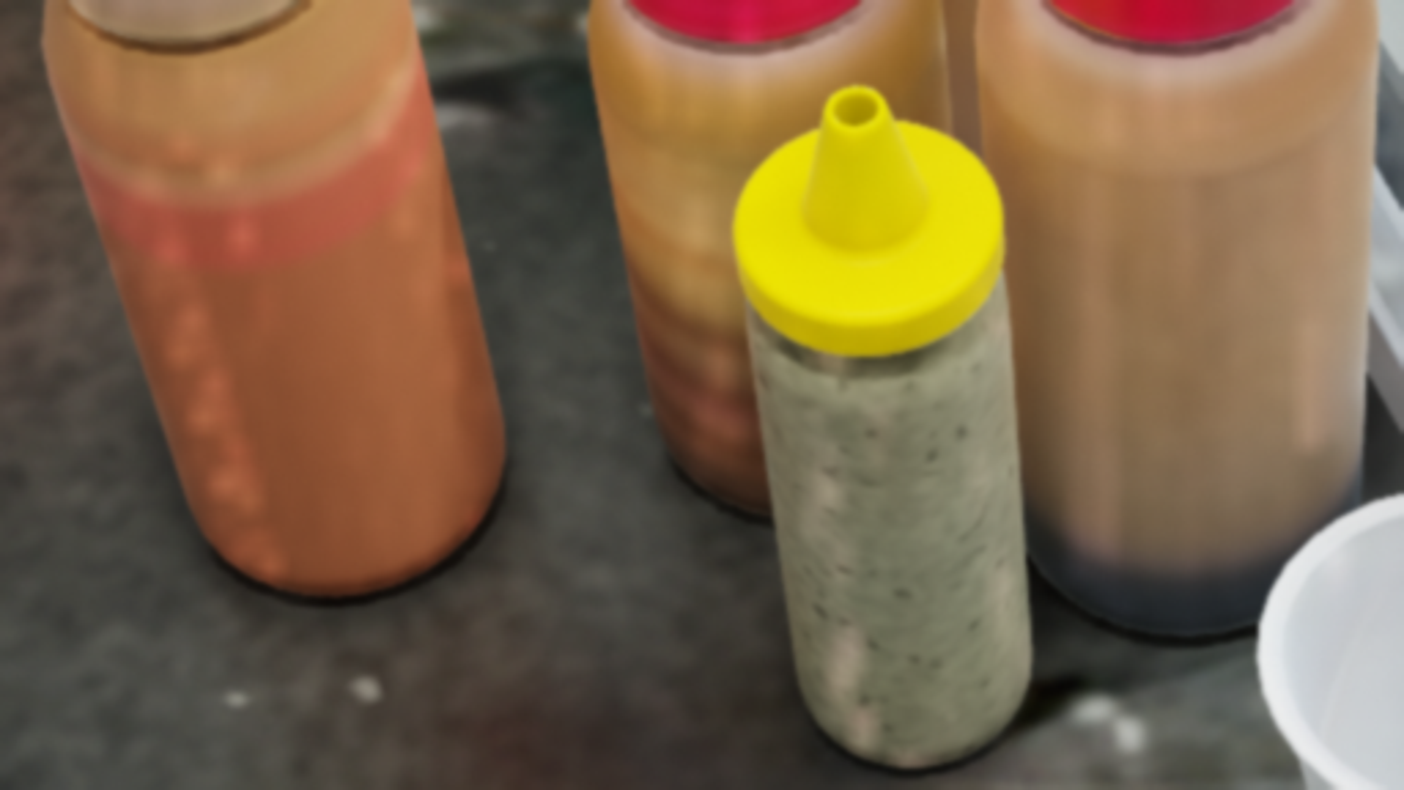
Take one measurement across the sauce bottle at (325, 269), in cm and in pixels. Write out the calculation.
Real size ≈ 6.7 cm
Endpoints: (126, 314), (463, 239)
Apparent size = √((463 − 126)² + (314 − 239)²) = 345 px
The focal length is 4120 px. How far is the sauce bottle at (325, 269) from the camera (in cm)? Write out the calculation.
Depth = focal length × real size / apparent size = 4120 × 6.7 / 345 = 80.0 cm
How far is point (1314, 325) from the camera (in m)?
0.757
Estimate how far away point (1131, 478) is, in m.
0.783
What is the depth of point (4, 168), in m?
0.939
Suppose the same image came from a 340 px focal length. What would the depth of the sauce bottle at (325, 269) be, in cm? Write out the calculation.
Depth = focal length × real size / apparent size = 340 × 6.7 / 345 = 6.6 cm
